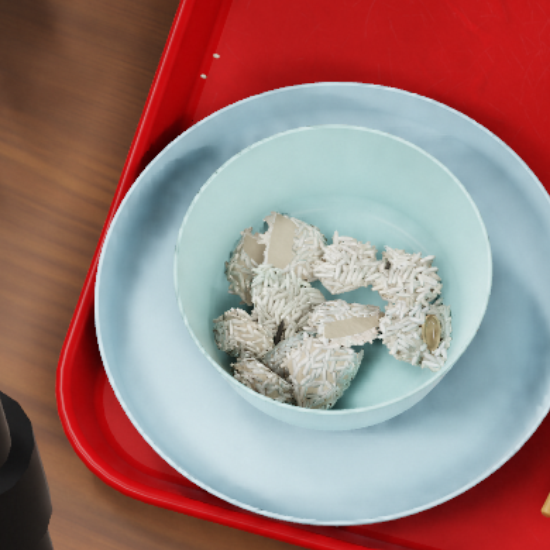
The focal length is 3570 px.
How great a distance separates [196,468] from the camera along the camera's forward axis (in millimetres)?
1352

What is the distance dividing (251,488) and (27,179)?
0.532ft

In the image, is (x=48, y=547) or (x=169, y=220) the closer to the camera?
(x=48, y=547)

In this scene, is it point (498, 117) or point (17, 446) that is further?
point (498, 117)

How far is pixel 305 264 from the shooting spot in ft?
4.510

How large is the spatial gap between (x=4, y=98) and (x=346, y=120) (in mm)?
138

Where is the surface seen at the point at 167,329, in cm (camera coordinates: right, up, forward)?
(-4.2, -2.1, 137.9)

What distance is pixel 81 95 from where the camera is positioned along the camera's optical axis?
56.29 inches

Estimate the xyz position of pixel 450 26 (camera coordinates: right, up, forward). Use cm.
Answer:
(7.0, 10.0, 143.4)

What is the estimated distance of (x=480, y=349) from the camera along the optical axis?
137.2 centimetres

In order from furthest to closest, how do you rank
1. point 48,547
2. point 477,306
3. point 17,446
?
point 477,306, point 48,547, point 17,446

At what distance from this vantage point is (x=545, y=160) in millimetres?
1408

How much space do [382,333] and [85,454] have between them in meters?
0.123

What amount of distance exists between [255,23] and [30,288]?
0.144m

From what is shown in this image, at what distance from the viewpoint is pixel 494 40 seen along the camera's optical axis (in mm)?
1430

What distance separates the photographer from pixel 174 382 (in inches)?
53.91

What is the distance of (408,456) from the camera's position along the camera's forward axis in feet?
4.444

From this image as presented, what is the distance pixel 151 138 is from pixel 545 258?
0.161 m

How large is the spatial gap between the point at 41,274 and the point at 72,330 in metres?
0.041

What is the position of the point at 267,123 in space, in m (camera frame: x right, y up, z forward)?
(-0.003, 0.060, 1.408)

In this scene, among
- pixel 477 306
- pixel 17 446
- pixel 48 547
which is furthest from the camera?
pixel 477 306

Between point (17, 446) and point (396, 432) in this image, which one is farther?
point (396, 432)

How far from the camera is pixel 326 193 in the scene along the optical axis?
54.72 inches
